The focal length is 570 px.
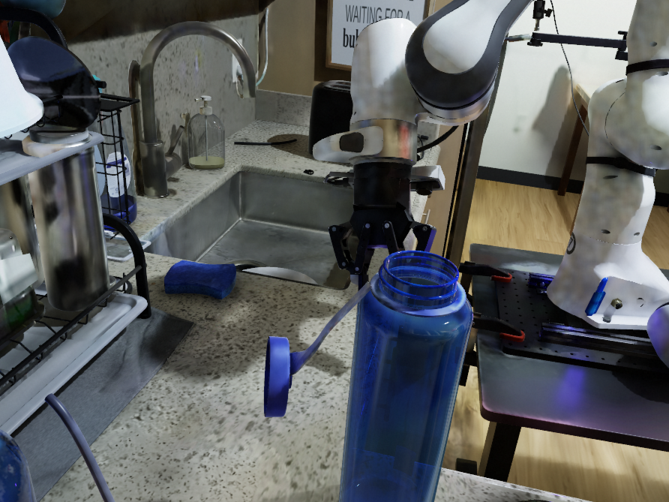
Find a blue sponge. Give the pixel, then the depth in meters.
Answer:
[185,278], 0.907 meters

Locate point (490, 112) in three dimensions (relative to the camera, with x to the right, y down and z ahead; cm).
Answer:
(65.2, -57.8, 235.6)

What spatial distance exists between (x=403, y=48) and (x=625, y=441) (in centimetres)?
62.7

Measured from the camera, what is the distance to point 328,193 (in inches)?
57.23

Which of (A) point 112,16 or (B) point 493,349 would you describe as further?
(A) point 112,16

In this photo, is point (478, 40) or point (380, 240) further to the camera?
point (380, 240)

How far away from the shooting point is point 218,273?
0.926 meters

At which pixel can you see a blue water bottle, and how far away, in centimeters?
(395, 475), 47.8 centimeters

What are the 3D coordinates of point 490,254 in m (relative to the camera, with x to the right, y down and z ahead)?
(0.360, 0.008, 1.307)

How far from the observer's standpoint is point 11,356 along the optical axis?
2.246 ft

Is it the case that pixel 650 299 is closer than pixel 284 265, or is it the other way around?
pixel 650 299

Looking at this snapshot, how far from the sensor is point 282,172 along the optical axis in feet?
4.788

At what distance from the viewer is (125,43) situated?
1.116 meters

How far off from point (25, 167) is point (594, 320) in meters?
0.864

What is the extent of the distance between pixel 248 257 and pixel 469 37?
0.880 m

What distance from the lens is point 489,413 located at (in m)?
0.831

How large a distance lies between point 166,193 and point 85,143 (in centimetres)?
58.0

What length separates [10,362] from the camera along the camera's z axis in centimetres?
67.4

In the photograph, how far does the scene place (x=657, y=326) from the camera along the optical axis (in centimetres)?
87.4
